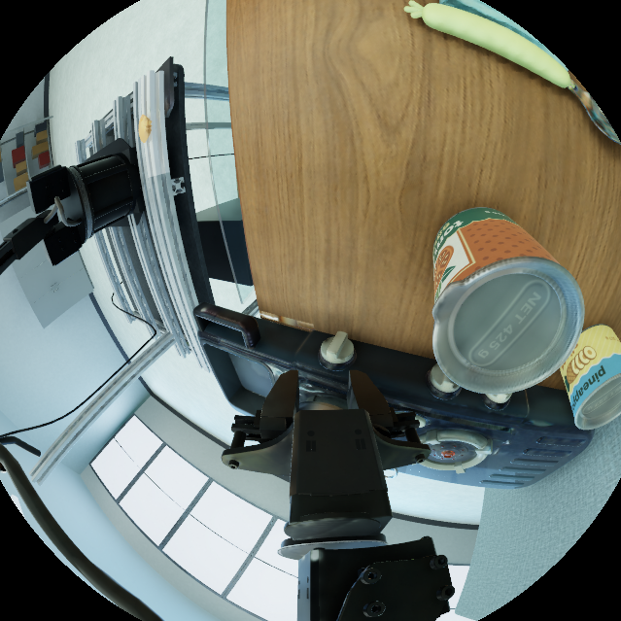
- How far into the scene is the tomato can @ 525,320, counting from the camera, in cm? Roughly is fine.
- 7 centimetres
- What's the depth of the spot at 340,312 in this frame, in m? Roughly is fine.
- 0.21 metres
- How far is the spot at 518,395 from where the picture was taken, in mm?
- 142 millimetres
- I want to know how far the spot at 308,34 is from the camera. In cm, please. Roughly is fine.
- 8 centimetres
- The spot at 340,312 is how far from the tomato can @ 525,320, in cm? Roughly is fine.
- 15 centimetres
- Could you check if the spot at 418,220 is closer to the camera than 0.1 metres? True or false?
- false
